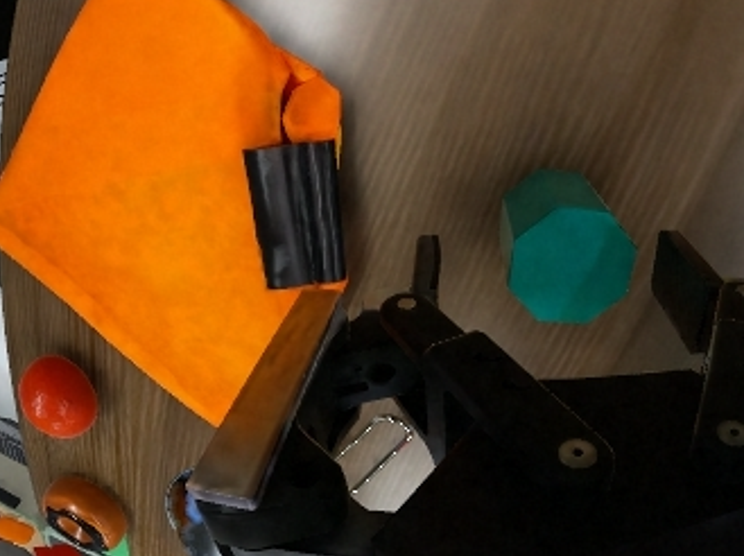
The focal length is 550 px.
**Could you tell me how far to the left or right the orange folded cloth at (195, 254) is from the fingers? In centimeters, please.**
12.2 cm left

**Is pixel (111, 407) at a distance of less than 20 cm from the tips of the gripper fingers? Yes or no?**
No

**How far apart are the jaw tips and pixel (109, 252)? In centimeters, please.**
~16.2 cm

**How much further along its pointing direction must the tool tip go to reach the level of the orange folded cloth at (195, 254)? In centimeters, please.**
~0.8 cm

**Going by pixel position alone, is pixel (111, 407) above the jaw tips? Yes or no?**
No

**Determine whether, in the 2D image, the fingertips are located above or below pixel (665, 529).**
Above

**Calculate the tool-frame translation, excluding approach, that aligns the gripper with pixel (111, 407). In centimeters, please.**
20.8 cm left; 10.6 cm down

